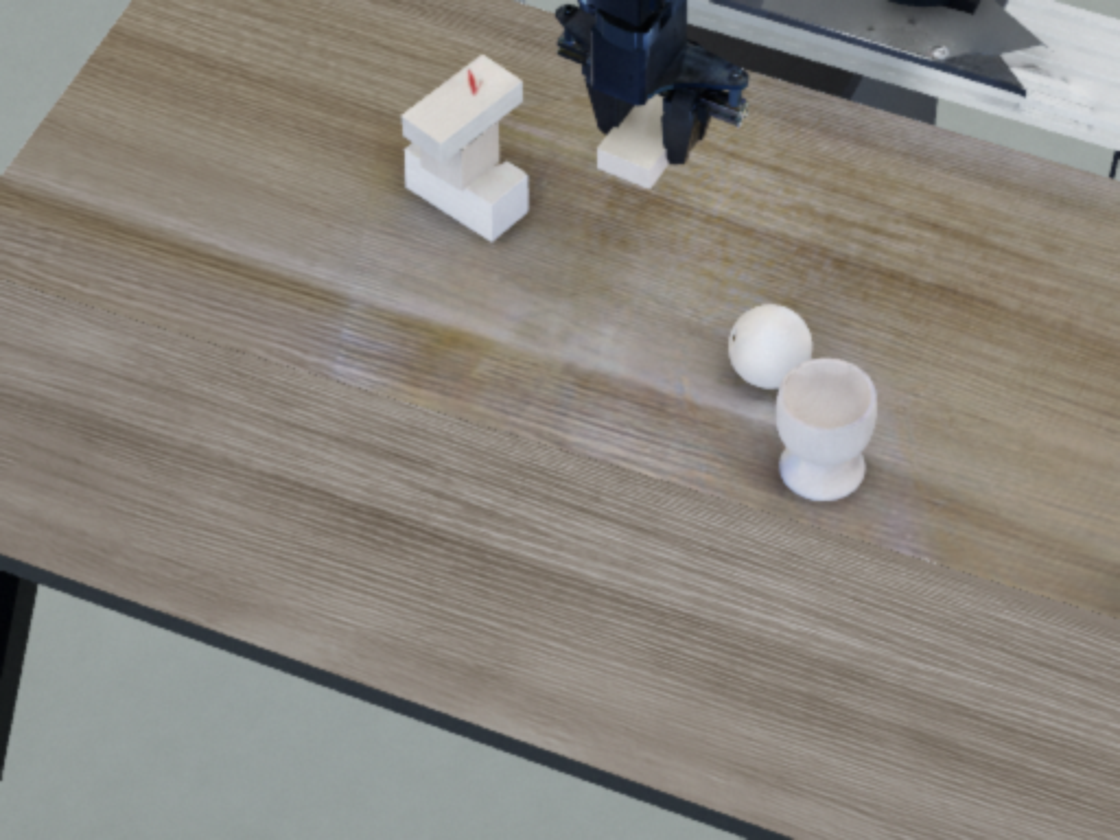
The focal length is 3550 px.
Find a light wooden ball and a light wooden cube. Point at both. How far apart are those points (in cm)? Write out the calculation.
Light wooden ball: at (757, 331), depth ≈ 176.4 cm
Light wooden cube: at (484, 149), depth ≈ 183.3 cm
Offset in the image plane ≈ 16.7 cm
Depth offset = 183.3 − 176.4 = 6.9 cm
Distance = √(offset in the image plane² + depth offset²) = √(16.7² + 6.9²) = 18.1 cm
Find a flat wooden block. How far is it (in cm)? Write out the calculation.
Position in the image: (473, 88)
Opposite edges: (415, 144), (508, 72)
Apparent size = √((508 − 415)² + (144 − 72)²) = 118 px
Real size ≈ 6.2 cm
Distance from the camera = focal length × real size ÷ apparent size = 3550 × 6.2 ÷ 118 = 186.5 cm
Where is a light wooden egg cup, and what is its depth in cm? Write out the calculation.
Position in the image: (823, 429)
Opposite edges: (826, 358), (826, 500)
Apparent size = 500 − 358 = 142 px
Real size ≈ 7.1 cm
Distance from the camera = focal length × real size ÷ apparent size = 3550 × 7.1 ÷ 142 = 177.5 cm
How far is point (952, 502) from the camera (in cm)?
174.4
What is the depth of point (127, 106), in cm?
192.6
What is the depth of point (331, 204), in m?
1.877
